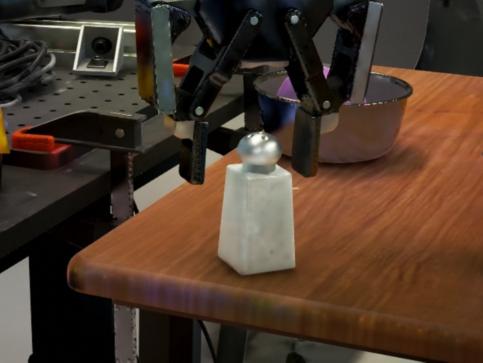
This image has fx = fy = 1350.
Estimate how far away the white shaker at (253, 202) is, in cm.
77.1
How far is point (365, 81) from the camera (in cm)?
77.2
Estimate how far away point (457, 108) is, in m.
1.16
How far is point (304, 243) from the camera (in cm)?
82.8
